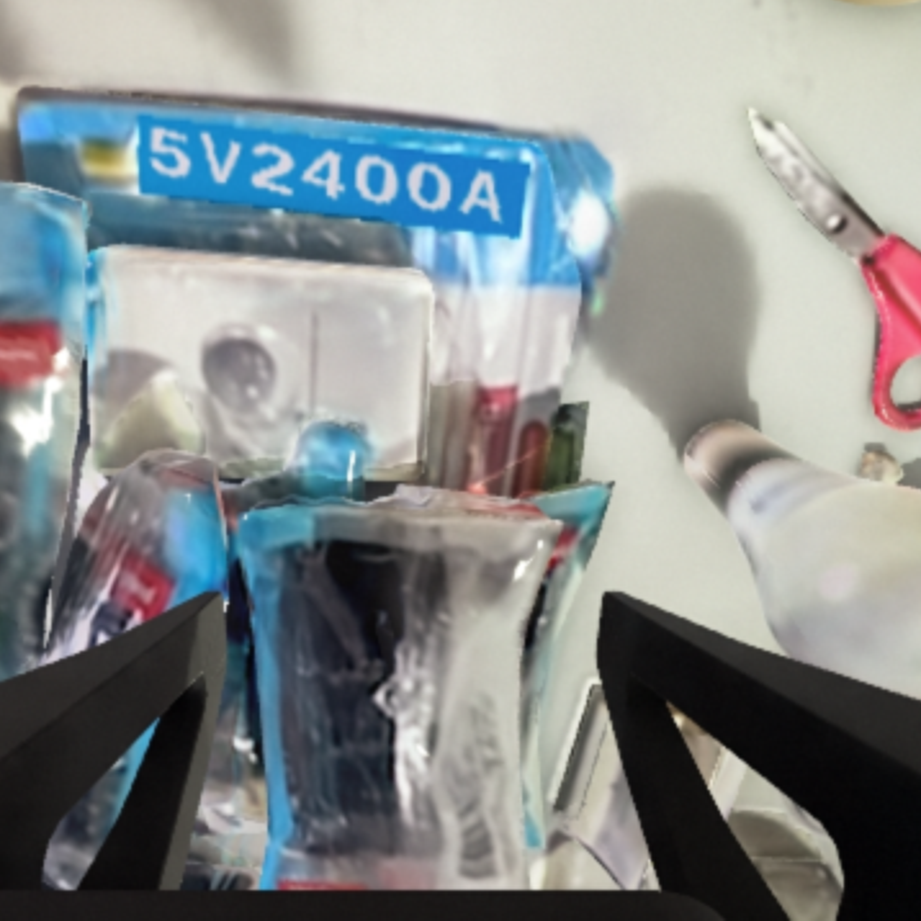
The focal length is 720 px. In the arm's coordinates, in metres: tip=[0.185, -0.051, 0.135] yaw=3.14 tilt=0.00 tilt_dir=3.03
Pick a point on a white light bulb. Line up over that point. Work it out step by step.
White light bulb: at (883, 605)
Where the gripper would land: (397, 418)
Gap right in the image ~ 0.103 m
Gap up in the image ~ -0.015 m
Image right, in the arm's axes = (cos(yaw), sin(yaw)) = (cos(3.14), sin(3.14)) = (-1.000, 0.002)
Image up, in the arm's axes = (-sin(yaw), cos(yaw)) = (-0.002, -1.000)
Move = gap right * image right + gap up * image up = 0.103 * (-1.000, 0.002) + (-0.015) * (-0.002, -1.000) = (-0.103, 0.015) m
Goal = tip + move = (0.185, -0.051) + (-0.103, 0.015) = (0.082, -0.036) m
Distance to move = sqrt((-0.103)**2 + 0.015**2) = 0.104 m
Lined up before moving (within 0.02 m)? 0.104 >= 0.02, so no
